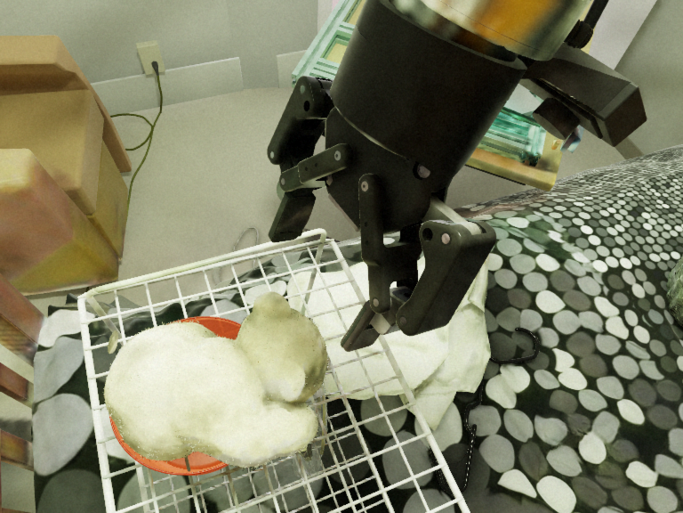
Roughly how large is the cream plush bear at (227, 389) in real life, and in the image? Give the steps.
Physical span ≈ 14.2 cm
Edges: (114, 423), (328, 360)
Apparent span = sqrt((328 - 114)^2 + (423 - 360)^2) = 223 px
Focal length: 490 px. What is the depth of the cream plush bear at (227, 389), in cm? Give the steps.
Distance from the camera = focal length * physical span / apparent span = 490 * 14.2 / 223 = 31.2 cm
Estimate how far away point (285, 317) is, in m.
0.330
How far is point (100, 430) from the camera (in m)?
0.372
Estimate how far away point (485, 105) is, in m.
0.197
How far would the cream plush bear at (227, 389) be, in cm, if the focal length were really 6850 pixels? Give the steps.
Distance from the camera = focal length * physical span / apparent span = 6850 * 14.2 / 223 = 436.2 cm
